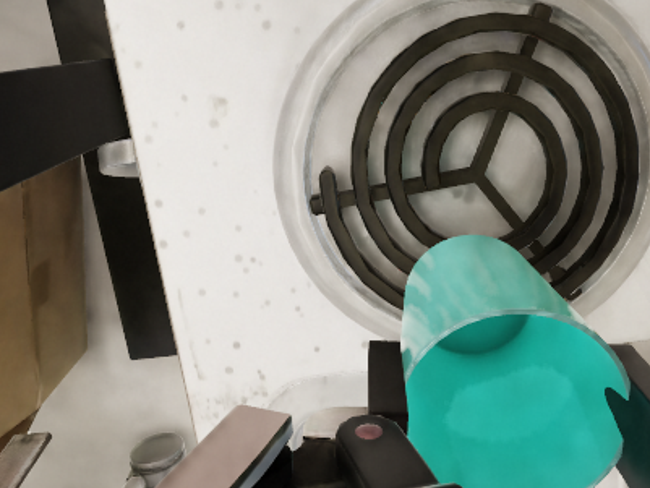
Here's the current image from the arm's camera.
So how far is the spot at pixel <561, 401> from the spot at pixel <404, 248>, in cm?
About 9.0 centimetres.
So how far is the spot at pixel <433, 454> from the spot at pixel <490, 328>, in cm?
About 5.8 centimetres.
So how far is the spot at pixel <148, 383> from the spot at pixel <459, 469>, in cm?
About 78.8 centimetres.
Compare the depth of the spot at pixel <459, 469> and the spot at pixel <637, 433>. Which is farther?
The spot at pixel <459, 469>.
